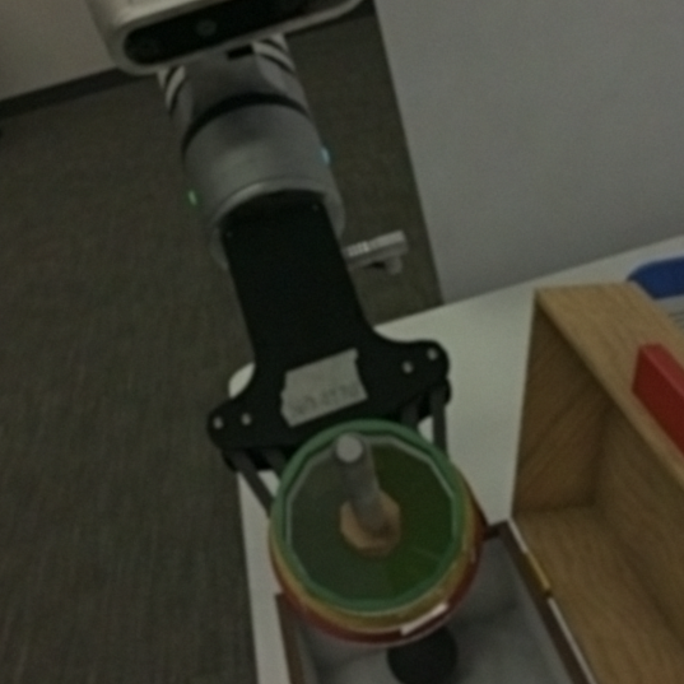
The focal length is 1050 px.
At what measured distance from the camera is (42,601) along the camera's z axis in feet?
6.312

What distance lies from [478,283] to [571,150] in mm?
141

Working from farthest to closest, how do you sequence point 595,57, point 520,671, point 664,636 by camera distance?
1. point 595,57
2. point 520,671
3. point 664,636

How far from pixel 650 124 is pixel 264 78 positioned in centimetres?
57.3

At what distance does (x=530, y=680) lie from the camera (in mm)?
416

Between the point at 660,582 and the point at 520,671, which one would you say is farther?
the point at 520,671

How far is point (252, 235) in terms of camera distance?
16.28 inches

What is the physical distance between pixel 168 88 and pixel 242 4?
0.318ft

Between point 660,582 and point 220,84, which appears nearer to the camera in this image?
point 660,582

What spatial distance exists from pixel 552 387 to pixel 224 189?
0.147m

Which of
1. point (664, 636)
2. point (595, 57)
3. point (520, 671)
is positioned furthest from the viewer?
point (595, 57)

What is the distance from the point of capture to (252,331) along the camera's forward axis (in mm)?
393

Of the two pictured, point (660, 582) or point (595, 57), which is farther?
point (595, 57)

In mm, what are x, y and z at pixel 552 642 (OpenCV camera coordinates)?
(77, 110, 376)

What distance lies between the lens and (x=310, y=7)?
37.2 centimetres

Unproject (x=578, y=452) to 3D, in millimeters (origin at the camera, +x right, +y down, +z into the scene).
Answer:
(96, 45, 422)

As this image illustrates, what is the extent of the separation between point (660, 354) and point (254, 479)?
0.480 ft

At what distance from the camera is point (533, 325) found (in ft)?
1.283

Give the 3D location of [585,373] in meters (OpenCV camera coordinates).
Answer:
(0.094, 0.012, 0.405)

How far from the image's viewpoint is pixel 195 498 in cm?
208.1

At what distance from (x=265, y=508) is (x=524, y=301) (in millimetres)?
578

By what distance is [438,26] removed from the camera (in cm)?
85.3

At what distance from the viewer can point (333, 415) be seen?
0.373 m
